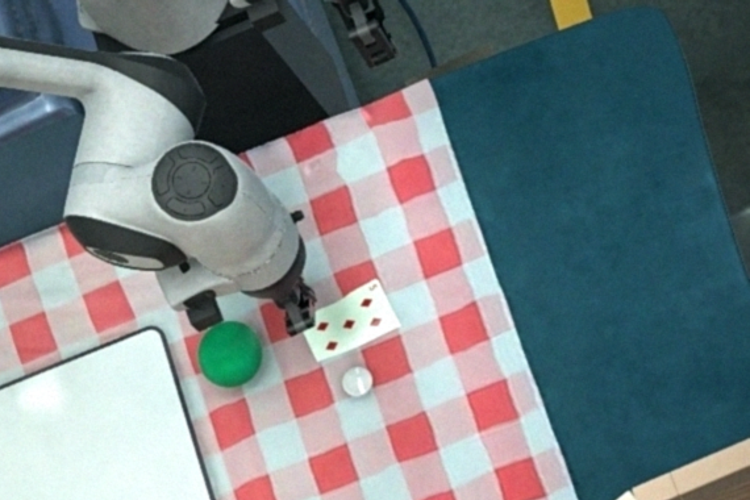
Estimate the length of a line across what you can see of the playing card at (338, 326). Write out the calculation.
Real size ≈ 8.6 cm
Opposite edges: (308, 341), (388, 302)
Size in the image = √((388 − 308)² + (341 − 302)²) = 89 px
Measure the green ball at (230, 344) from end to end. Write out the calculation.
Real size ≈ 6.4 cm
Opposite edges: (230, 321), (230, 388)
Size in the image = 388 − 321 = 67 px
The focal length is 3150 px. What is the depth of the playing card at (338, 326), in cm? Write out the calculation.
Distance = focal length × real size / size in the image = 3150 × 8.6 / 89 = 304.4 cm
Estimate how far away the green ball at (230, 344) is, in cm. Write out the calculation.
Distance = focal length × real size / size in the image = 3150 × 6.4 / 67 = 300.9 cm
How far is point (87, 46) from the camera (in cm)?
336.1
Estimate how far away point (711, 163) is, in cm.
293.8
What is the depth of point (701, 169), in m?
2.94
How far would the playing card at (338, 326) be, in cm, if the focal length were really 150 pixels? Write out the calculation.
Distance = focal length × real size / size in the image = 150 × 8.6 / 89 = 14.5 cm
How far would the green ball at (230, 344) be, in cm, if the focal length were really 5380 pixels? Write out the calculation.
Distance = focal length × real size / size in the image = 5380 × 6.4 / 67 = 513.9 cm
